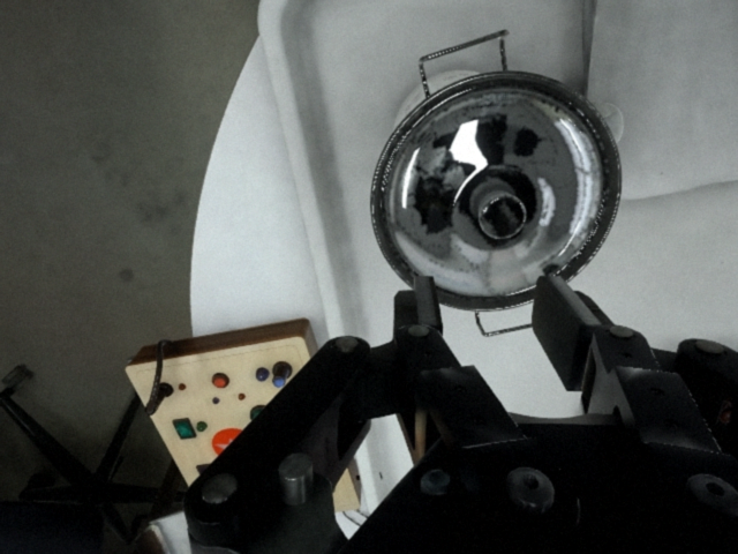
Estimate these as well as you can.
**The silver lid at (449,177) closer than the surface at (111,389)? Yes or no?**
yes

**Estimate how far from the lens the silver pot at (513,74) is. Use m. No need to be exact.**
I'd say 0.17 m.

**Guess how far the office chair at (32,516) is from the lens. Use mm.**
The office chair at (32,516) sits about 960 mm away.

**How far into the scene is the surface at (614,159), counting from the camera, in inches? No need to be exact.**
7 in or so.

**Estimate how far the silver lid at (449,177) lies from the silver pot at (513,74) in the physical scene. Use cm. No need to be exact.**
I get 4 cm.

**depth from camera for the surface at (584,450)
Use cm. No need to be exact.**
Estimated at 9 cm.

